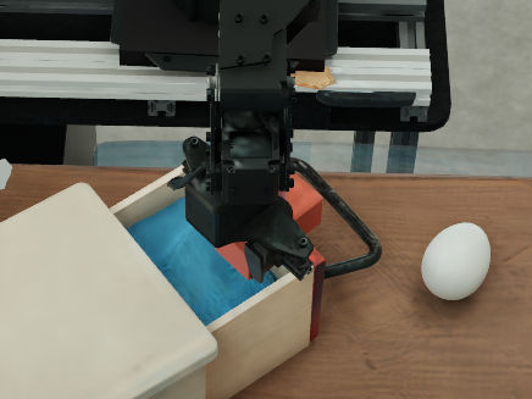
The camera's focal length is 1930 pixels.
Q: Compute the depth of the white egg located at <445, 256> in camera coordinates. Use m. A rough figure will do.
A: Around 1.2 meters
